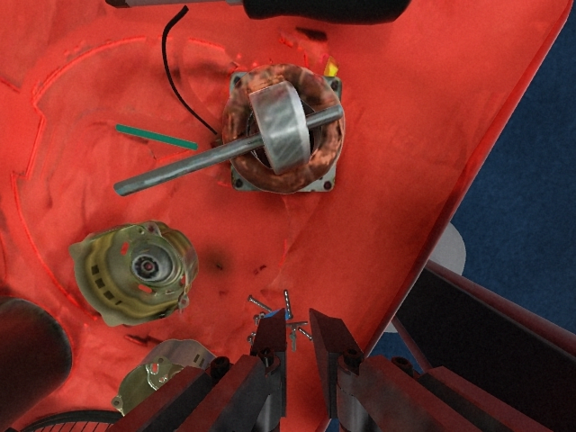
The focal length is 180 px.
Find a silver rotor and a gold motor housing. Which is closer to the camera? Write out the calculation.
Silver rotor: at (285, 150), depth ≈ 8.8 cm
Gold motor housing: at (100, 251), depth ≈ 14.8 cm
Depths: 8.8 < 14.8
Closer: silver rotor
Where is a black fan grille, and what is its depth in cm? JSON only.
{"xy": [112, 418], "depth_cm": 18.3}
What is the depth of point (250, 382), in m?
0.041
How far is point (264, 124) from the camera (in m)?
0.081
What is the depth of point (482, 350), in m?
0.284
